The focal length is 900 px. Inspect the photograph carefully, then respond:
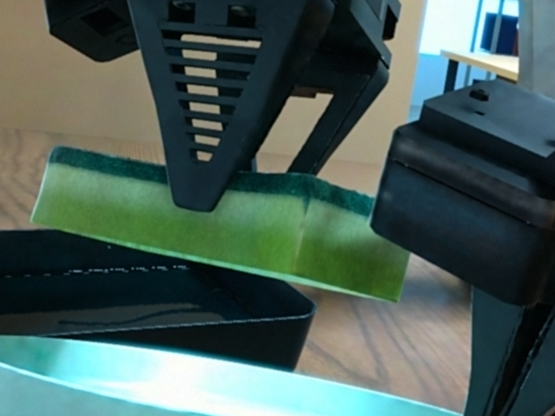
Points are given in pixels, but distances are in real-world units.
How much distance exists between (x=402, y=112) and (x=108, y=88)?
1.321 feet

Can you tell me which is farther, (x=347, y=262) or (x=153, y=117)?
(x=153, y=117)

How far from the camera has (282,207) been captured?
0.265m

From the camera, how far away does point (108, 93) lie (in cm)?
119.3

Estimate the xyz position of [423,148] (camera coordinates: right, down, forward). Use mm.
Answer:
(30, -12, 189)

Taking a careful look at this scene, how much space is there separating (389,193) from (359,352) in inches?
17.65

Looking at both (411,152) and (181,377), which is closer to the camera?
(411,152)

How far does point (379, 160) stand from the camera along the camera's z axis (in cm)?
127.2

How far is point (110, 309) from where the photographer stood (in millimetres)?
615

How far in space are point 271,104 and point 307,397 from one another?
164mm

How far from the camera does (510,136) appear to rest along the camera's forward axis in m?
0.189

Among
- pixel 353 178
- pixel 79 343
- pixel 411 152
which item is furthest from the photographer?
pixel 353 178

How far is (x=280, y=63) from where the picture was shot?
271 millimetres

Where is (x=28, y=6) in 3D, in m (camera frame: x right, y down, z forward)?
(-0.320, -0.259, 1.145)

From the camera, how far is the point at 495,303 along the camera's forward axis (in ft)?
0.809

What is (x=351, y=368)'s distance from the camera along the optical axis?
605 mm

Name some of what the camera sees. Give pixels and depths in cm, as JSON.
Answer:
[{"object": "pale green plate", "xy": [75, 399], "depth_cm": 23.3}, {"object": "green sponge", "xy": [137, 194], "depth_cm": 29.3}]

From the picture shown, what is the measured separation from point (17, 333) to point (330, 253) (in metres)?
0.345
